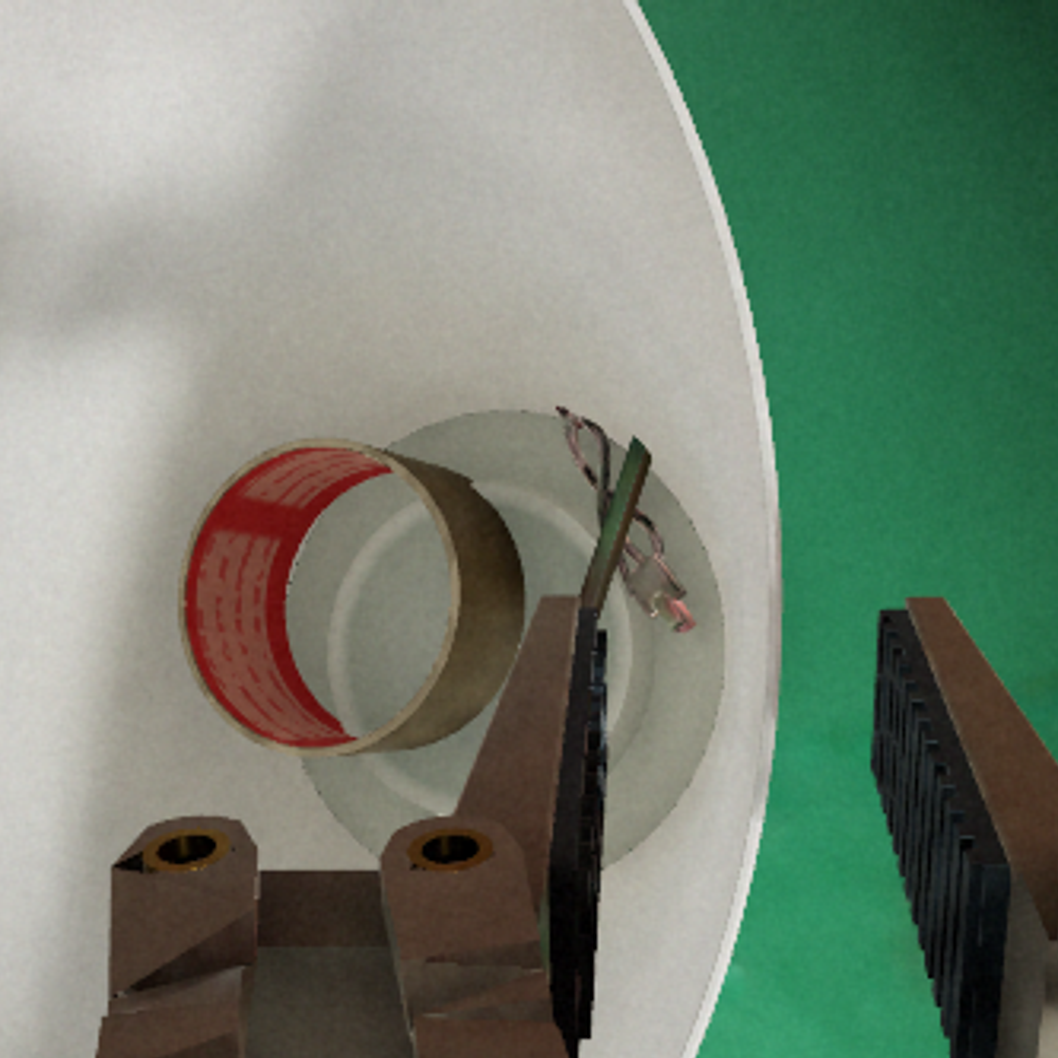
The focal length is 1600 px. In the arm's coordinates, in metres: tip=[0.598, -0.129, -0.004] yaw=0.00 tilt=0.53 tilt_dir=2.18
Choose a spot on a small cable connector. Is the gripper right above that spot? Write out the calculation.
Small cable connector: pixel (665, 595)
Going straight down, the gripper lands at: (765, 690)
Offset right in the picture ~ -0.084 m
Offset up in the picture ~ 0.024 m
Picture right, in the arm's axes = (cos(yaw), sin(yaw)) = (cos(0.00), sin(0.00)) = (1.000, 0.000)
Picture up, in the arm's axes = (-sin(yaw), cos(yaw)) = (0.000, 1.000)
Move = offset right * picture right + offset up * picture up = -0.084 * (1.000, 0.000) + 0.024 * (0.000, 1.000) = (-0.084, 0.024) m
Target = tip + move = (0.598, -0.129) + (-0.084, 0.024) = (0.514, -0.105) m
Distance to move = sqrt((-0.084)**2 + 0.024**2) = 0.087 m
Lined up (within 0.02 m)? 0.087 >= 0.02, so no
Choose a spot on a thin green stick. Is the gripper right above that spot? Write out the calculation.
Thin green stick: pixel (602, 560)
Going straight down, the gripper lands at: (765, 690)
Offset right in the picture ~ -0.100 m
Offset up in the picture ~ 0.033 m
Picture right, in the arm's axes = (cos(yaw), sin(yaw)) = (cos(0.00), sin(0.00)) = (1.000, 0.000)
Picture up, in the arm's axes = (-sin(yaw), cos(yaw)) = (0.000, 1.000)
Move = offset right * picture right + offset up * picture up = -0.100 * (1.000, 0.000) + 0.033 * (0.000, 1.000) = (-0.100, 0.033) m
Target = tip + move = (0.598, -0.129) + (-0.100, 0.033) = (0.498, -0.096) m
Distance to move = sqrt((-0.100)**2 + 0.033**2) = 0.105 m
Lined up (within 0.02 m)? 0.105 >= 0.02, so no
